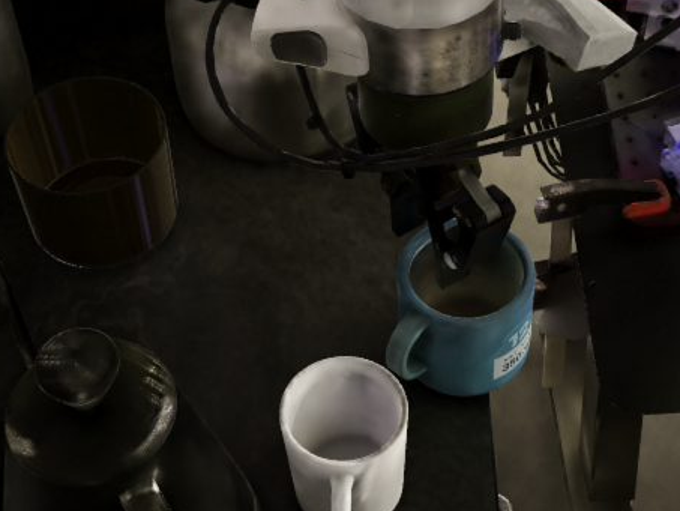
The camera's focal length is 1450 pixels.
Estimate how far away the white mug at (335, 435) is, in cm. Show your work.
Physical span: about 6.9 cm
Endpoints: (282, 435), (406, 435)
Apparent span = 406 - 282 = 124 px
Depth = focal length * physical span / apparent span = 1450 * 6.9 / 124 = 80.7 cm
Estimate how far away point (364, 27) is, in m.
0.723
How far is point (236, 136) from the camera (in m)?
1.034
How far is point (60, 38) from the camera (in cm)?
114.2
